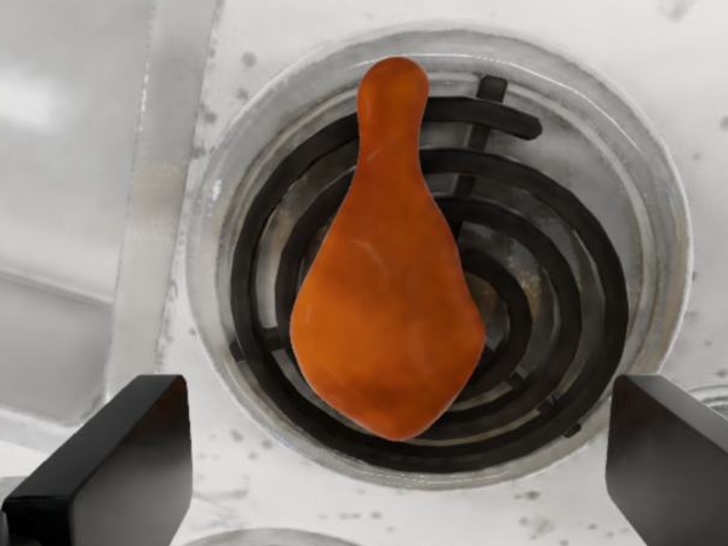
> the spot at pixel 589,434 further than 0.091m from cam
Yes.
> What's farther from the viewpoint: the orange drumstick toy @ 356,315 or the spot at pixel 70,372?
Of the orange drumstick toy @ 356,315 and the spot at pixel 70,372, the one with the larger depth is the spot at pixel 70,372.
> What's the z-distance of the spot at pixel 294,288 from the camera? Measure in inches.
The z-distance from the camera to the spot at pixel 294,288 is 5.3in.
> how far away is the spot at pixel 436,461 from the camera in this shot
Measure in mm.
The spot at pixel 436,461 has a depth from the camera of 151mm.
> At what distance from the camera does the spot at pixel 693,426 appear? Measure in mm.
In this image, the depth of the spot at pixel 693,426 is roughly 68mm.
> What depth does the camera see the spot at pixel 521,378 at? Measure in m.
The spot at pixel 521,378 sits 0.145m from the camera.
